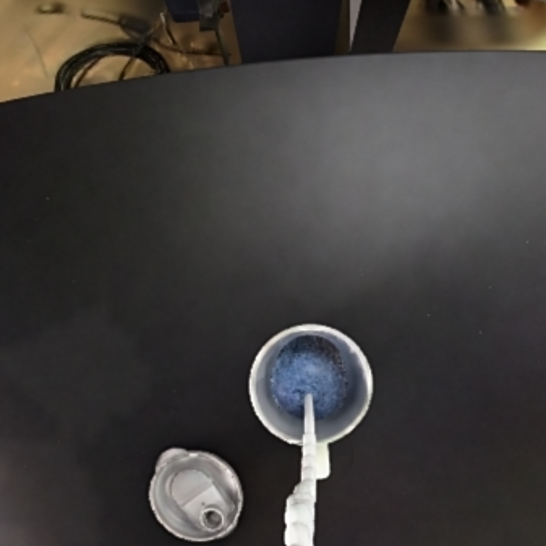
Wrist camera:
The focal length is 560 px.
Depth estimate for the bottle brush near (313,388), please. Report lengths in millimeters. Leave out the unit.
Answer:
411
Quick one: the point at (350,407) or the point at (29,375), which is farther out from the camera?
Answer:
point at (29,375)
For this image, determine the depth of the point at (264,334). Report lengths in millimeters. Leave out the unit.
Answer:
508
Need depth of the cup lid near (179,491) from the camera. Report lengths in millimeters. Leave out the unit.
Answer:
492
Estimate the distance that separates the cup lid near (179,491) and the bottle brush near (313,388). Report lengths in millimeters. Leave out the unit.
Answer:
186
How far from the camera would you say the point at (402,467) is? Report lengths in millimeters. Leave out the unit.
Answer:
494
